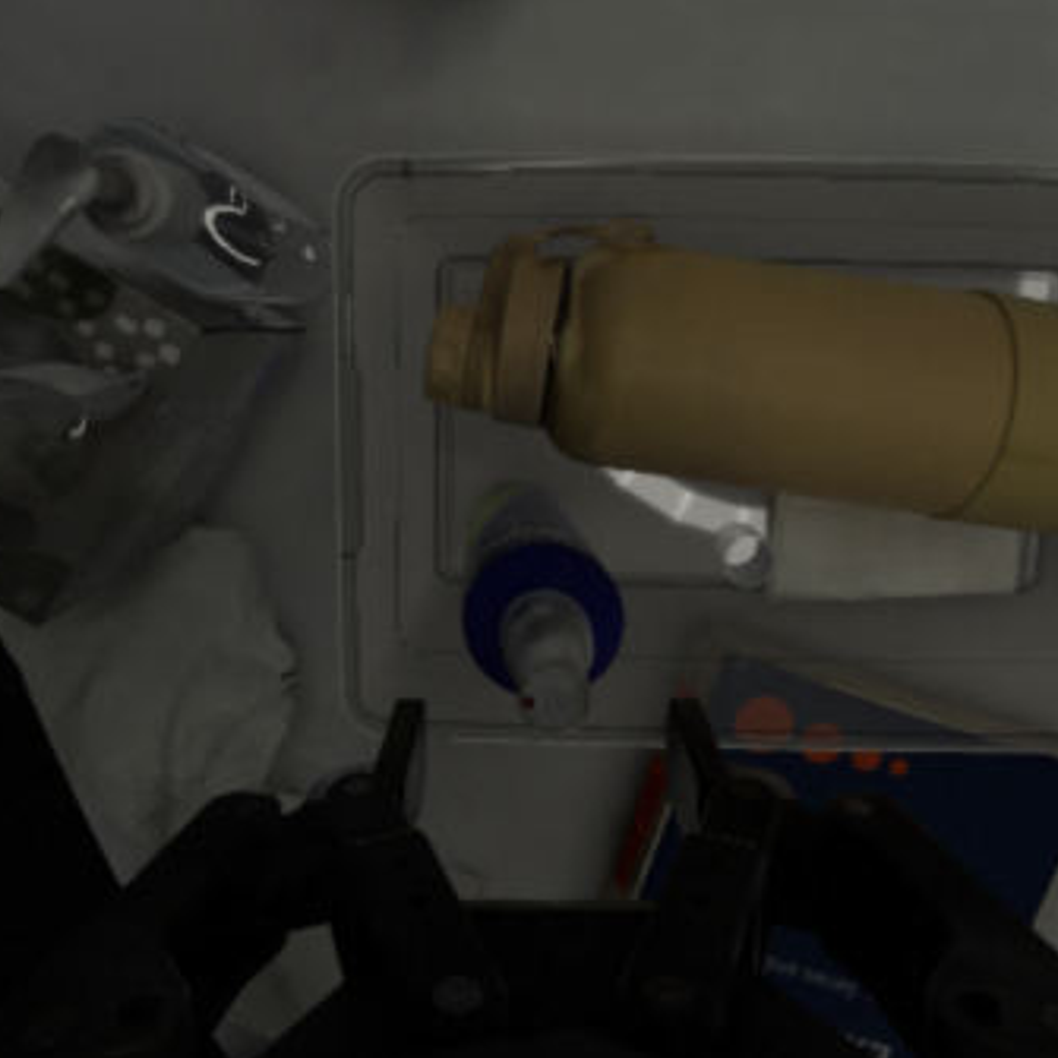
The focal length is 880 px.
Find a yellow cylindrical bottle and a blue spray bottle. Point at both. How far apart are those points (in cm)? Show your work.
Yellow cylindrical bottle: at (964, 450), depth ≈ 31.6 cm
Blue spray bottle: at (544, 554), depth ≈ 27.1 cm
Difference in the image plane ≈ 15.5 cm
Depth difference = 31.6 − 27.1 = 4.5 cm
Straight-line distance = √(difference in the image plane² + depth difference²) = √(15.5² + 4.5²) = 16.1 cm
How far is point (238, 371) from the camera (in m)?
0.339
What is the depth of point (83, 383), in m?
0.226
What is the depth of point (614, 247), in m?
0.328
